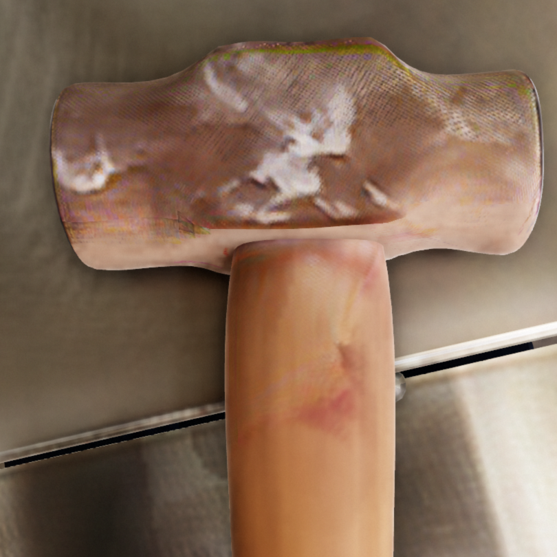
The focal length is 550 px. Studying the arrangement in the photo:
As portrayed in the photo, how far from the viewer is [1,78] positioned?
12.3cm

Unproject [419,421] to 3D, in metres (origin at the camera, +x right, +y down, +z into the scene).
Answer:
(0.031, 0.032, 0.122)

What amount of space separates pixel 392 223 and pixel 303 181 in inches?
0.58

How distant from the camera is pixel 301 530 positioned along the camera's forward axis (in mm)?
78

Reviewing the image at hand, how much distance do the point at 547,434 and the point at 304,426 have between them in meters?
0.069

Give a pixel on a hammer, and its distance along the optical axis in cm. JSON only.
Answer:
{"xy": [312, 404], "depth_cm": 8.2}

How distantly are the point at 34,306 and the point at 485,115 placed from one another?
0.092m

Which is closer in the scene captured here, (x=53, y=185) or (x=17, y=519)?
(x=53, y=185)

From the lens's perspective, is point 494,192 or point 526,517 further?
point 526,517

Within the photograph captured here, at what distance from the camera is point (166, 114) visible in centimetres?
8.5

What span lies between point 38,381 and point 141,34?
0.078 meters

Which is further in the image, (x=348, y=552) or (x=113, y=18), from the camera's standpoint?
(x=113, y=18)

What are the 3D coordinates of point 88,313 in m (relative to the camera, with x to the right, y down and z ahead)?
(-0.039, 0.007, 0.113)

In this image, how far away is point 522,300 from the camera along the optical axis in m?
0.112

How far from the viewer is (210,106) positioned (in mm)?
85

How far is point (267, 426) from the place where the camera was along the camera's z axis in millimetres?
82

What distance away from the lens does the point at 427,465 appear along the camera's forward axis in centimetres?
12.0

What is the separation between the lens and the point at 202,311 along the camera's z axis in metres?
0.112
